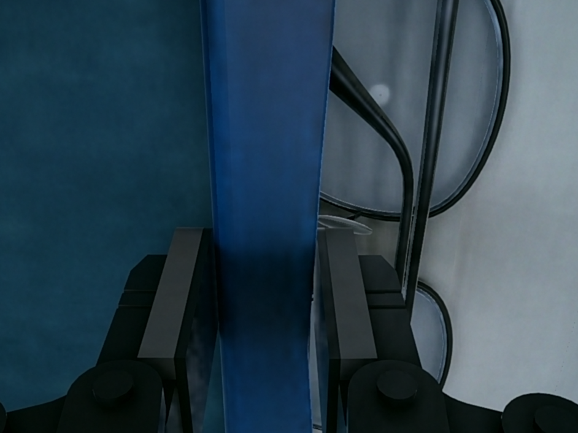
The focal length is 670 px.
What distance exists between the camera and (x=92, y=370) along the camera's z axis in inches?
3.44

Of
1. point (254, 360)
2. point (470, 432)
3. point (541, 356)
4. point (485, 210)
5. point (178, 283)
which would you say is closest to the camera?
point (470, 432)

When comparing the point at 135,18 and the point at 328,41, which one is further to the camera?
the point at 135,18

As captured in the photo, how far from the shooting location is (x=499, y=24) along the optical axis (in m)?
0.125

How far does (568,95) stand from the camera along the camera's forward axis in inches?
5.32

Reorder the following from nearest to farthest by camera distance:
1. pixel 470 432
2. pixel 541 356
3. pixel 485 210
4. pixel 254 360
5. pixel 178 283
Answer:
pixel 470 432 → pixel 178 283 → pixel 254 360 → pixel 485 210 → pixel 541 356

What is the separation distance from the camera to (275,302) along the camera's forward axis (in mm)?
121

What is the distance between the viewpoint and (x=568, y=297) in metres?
0.161

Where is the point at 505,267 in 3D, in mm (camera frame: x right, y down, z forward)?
(51, 12, 157)

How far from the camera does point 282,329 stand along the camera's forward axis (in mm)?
124

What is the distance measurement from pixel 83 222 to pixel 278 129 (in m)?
0.077

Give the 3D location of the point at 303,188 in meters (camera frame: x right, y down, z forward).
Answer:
(0.002, -0.005, 0.110)

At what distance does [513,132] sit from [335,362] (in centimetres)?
7.3

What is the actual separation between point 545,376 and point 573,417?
10.3 centimetres

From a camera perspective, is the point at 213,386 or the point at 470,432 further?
the point at 213,386

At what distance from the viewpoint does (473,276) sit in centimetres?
15.8

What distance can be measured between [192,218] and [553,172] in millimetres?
83

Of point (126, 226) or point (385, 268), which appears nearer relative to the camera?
point (385, 268)

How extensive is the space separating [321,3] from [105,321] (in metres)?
0.114

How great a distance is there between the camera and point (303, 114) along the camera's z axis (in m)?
0.103

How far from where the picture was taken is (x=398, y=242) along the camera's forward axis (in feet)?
0.418

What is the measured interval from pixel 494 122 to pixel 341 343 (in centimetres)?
6.5

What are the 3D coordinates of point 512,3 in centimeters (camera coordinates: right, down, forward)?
(4.2, -4.0, 12.6)
